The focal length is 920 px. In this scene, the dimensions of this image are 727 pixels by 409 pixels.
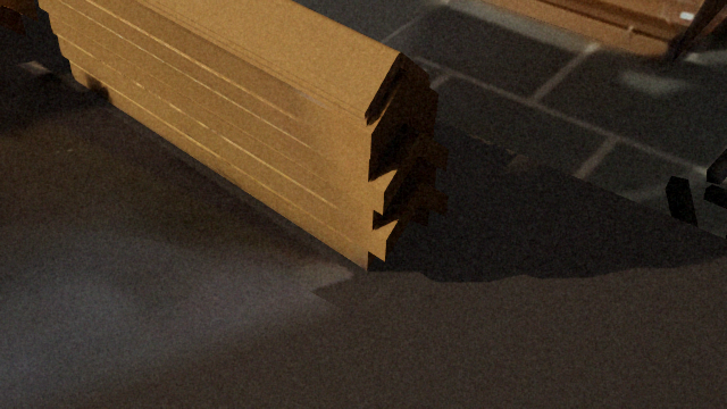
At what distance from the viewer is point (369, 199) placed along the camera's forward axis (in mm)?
607

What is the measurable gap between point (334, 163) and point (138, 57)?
21.7 cm

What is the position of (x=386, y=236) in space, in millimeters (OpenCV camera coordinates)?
(16, 22, 615)

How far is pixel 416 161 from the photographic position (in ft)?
2.044

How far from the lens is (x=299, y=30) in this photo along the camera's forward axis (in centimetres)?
61.0

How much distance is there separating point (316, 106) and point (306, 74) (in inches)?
0.85

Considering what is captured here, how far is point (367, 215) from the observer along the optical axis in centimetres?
61.6

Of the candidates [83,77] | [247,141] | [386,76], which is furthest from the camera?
[83,77]

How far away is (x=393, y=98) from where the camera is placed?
57.5cm

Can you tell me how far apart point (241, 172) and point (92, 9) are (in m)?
0.189

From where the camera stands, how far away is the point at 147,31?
704 millimetres

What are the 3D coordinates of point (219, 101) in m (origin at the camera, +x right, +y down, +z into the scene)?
(-0.106, -0.076, 0.679)

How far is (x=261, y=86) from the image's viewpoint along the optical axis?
2.077ft

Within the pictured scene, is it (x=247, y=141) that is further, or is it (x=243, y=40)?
(x=247, y=141)

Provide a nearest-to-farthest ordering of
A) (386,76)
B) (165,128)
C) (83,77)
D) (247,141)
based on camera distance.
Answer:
(386,76)
(247,141)
(165,128)
(83,77)

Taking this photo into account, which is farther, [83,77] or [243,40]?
[83,77]

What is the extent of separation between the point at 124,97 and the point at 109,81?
20 millimetres

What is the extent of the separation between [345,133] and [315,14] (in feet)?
0.274

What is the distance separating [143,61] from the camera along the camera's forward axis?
72.9 cm

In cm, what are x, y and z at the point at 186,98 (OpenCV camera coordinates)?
(-13.6, -8.1, 70.9)

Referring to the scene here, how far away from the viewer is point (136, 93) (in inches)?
29.95

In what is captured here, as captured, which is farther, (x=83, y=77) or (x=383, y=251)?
(x=83, y=77)

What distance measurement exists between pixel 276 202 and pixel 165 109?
5.15 inches
